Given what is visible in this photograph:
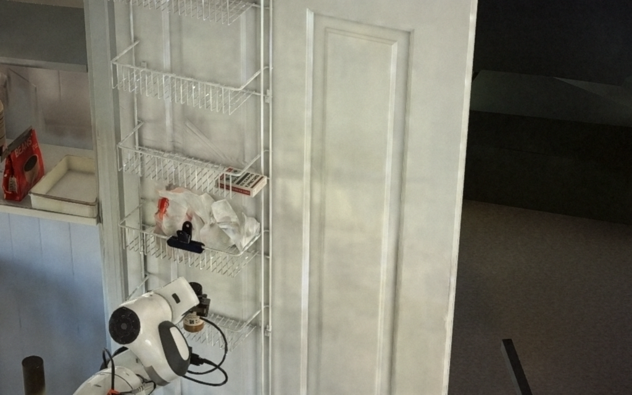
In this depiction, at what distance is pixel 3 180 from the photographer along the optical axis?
362.3 centimetres

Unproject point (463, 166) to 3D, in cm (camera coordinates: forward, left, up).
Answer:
(309.7, -29.1, 6.0)

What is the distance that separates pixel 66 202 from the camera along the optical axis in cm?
357.6

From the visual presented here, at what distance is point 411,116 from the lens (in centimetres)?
305.9

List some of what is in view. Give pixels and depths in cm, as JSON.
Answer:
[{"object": "cream tray", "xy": [44, 193], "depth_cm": 366.6}, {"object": "black clip", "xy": [185, 245], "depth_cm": 328.4}, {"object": "red coffee bag", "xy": [16, 175], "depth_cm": 360.5}]

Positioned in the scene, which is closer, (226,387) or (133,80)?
(133,80)

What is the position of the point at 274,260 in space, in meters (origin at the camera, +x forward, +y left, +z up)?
(3.369, 0.088, -0.134)

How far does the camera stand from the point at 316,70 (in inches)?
122.44

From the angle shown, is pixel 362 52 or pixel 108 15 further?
pixel 108 15

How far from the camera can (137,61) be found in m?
3.271

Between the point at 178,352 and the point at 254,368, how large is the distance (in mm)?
588

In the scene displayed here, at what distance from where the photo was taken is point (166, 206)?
130.45 inches

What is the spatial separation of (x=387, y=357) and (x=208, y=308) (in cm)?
43.5

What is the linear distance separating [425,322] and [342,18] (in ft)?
2.231

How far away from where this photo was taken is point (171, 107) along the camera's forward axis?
3301 mm

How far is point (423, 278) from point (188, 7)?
73.2cm

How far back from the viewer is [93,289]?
4.062 m

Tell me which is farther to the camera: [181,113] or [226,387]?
[226,387]
